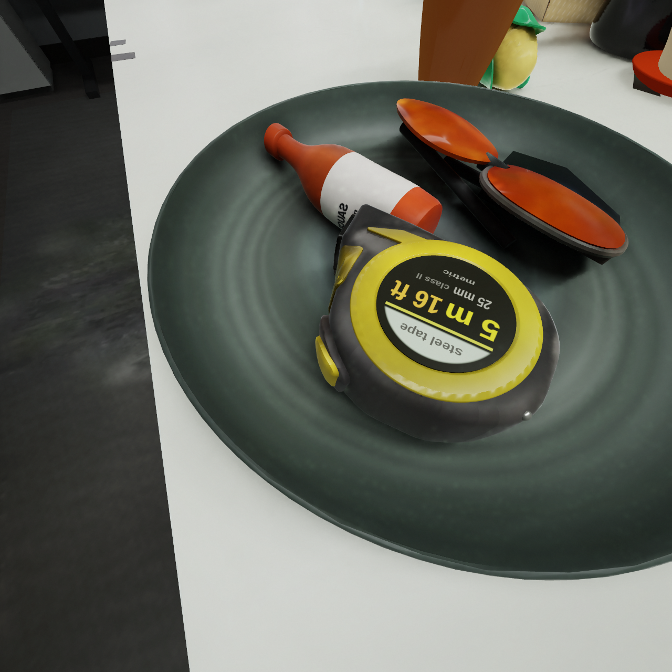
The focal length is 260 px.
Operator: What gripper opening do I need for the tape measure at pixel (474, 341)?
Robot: 65 millimeters
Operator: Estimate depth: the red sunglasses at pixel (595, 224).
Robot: 115 millimeters
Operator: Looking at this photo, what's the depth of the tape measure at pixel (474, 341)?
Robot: 74 millimeters
